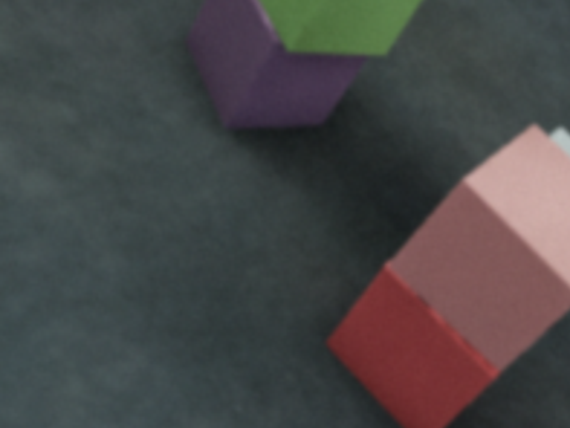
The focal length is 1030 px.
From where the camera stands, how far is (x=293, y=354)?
0.51 metres

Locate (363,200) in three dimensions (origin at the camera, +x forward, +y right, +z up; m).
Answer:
(0.604, 0.046, 0.008)

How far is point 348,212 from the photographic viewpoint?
593 mm

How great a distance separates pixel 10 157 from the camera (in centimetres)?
51.2

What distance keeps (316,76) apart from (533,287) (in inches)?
8.20

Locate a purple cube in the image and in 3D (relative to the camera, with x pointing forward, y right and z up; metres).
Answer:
(232, 76), at (0.579, -0.029, 0.077)

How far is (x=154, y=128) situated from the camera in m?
0.57

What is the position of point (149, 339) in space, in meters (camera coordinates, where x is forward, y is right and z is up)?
(0.481, -0.062, -0.057)

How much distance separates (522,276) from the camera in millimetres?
430

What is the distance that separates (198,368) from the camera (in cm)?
48.3

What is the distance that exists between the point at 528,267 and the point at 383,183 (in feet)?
0.67

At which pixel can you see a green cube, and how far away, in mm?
(360,18), 545 mm

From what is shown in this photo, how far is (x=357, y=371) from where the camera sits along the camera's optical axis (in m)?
0.52

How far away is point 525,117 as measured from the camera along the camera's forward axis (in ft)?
2.42

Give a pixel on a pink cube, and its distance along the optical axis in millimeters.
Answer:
[516, 232], 423 millimeters
